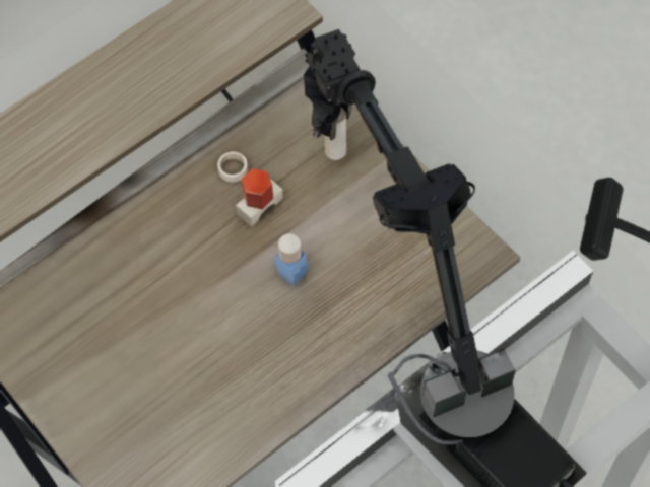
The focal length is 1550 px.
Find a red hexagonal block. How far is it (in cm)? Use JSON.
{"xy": [262, 184], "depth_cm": 204.6}
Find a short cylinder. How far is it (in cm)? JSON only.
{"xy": [287, 247], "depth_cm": 198.6}
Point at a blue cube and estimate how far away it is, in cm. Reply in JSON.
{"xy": [293, 271], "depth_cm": 201.6}
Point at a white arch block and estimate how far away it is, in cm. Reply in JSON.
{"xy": [253, 213], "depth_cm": 207.1}
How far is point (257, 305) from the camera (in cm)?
204.0
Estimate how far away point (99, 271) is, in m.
2.062
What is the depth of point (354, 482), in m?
1.983
